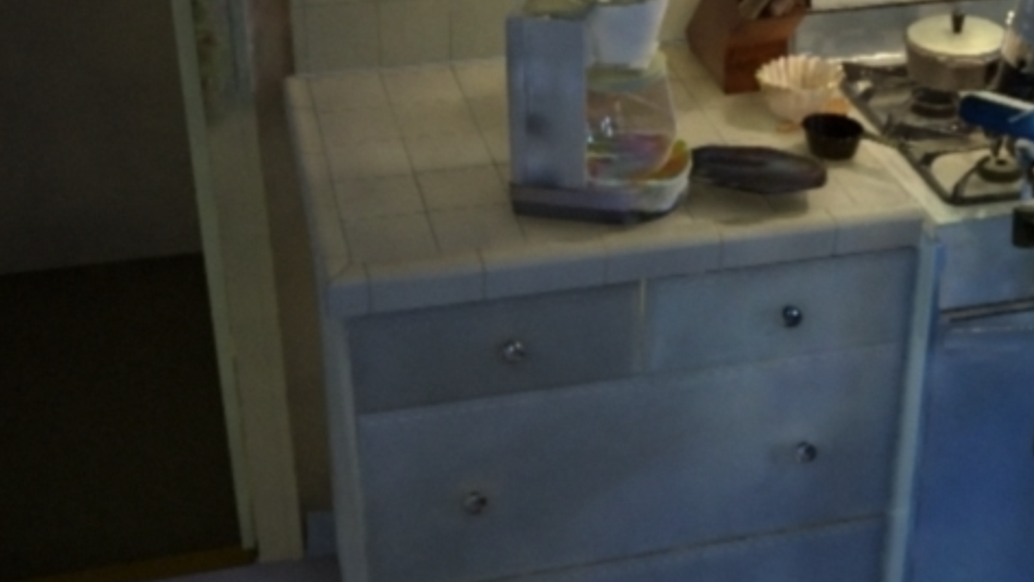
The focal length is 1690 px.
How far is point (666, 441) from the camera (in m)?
2.30
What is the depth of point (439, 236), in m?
2.14
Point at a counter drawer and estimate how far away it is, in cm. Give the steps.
Pixel: (382, 347)
Endpoints: (351, 366), (640, 328)
Apparent span = sqrt((640 - 351)^2 + (366 - 328)^2) = 291 px
Actual span: about 37.5 cm
Depth = focal length * actual span / apparent span = 1690 * 37.5 / 291 = 217.8 cm
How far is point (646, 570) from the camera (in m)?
2.41
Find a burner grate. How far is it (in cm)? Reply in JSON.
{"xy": [928, 155], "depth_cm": 234.7}
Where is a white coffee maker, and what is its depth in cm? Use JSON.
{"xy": [614, 33], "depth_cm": 207.8}
